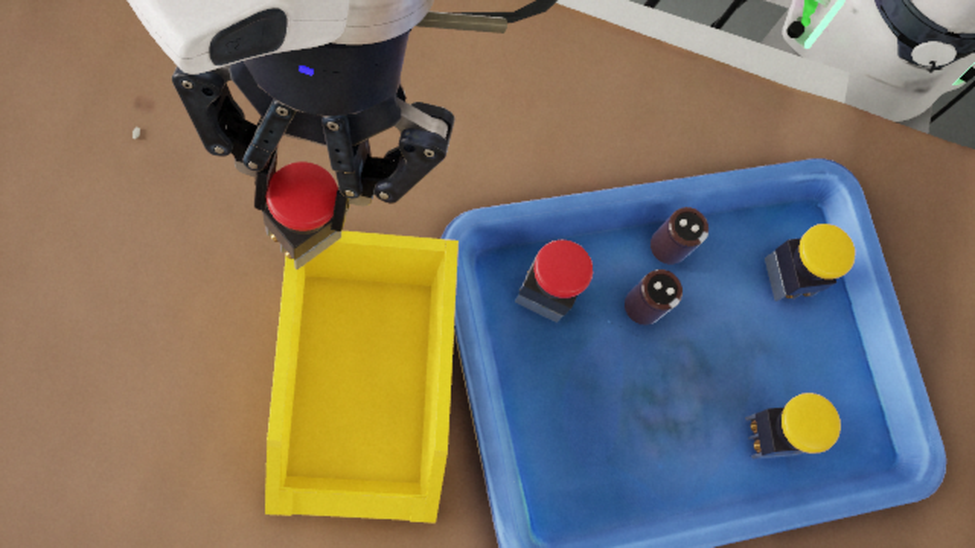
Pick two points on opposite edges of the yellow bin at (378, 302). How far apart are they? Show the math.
Physical span ≈ 18.6 cm
Edges: (353, 517), (368, 233)
Span in the image = √((368 − 353)² + (517 − 233)²) = 284 px
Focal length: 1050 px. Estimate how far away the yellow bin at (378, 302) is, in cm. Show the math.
Distance from the camera = focal length × physical span / span in the image = 1050 × 18.6 / 284 = 68.8 cm
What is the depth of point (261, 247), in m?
0.751
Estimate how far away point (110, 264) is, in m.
0.731
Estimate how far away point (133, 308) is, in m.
0.725
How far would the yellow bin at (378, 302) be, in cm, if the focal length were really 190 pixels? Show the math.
Distance from the camera = focal length × physical span / span in the image = 190 × 18.6 / 284 = 12.4 cm
